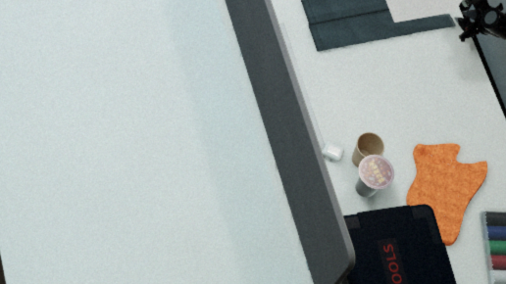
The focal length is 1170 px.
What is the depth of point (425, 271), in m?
2.86
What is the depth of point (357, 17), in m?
3.30
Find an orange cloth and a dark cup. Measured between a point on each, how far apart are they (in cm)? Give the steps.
Orange cloth: at (455, 192), depth ≈ 307.6 cm
Dark cup: at (382, 174), depth ≈ 295.0 cm
Gap in the image plane ≈ 21.5 cm
Depth gap = 307.6 - 295.0 = 12.6 cm
Straight-line distance = √(gap in the image plane² + depth gap²) = √(21.5² + 12.6²) = 24.9 cm
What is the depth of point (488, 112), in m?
3.23
